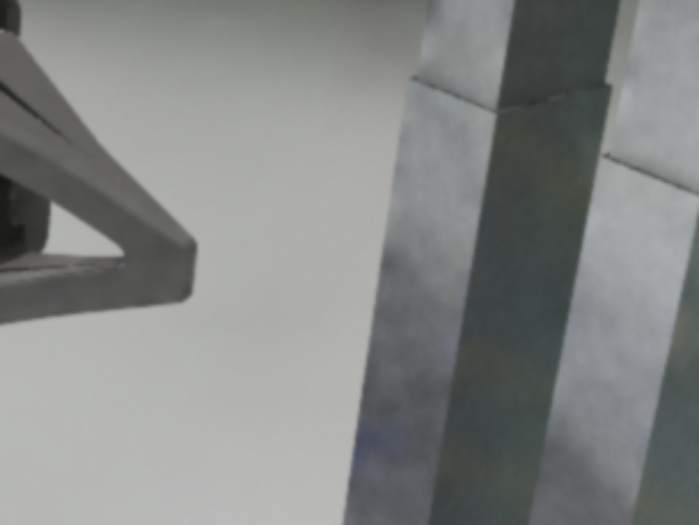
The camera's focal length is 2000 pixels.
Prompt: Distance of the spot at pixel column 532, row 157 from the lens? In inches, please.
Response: 30.9

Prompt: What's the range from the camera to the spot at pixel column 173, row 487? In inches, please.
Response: 90.3

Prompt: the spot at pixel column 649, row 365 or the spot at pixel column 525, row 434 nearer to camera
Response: spot at pixel column 649, row 365

